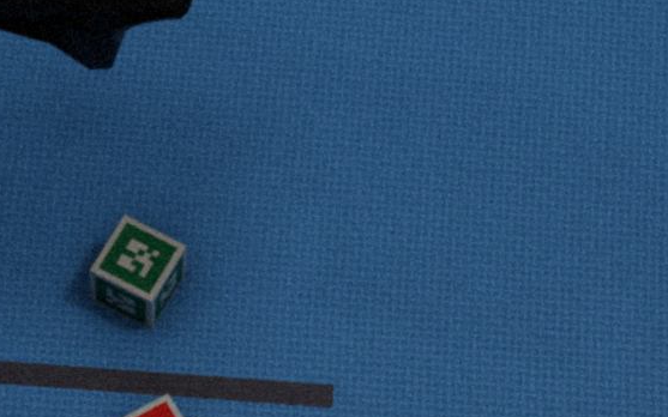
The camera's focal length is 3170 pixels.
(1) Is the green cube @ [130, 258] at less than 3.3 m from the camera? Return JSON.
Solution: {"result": true}
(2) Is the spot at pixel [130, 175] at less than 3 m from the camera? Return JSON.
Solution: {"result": true}
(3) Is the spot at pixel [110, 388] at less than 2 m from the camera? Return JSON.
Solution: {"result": true}
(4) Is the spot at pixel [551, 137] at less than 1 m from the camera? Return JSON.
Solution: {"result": false}
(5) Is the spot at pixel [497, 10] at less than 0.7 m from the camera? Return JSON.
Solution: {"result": false}
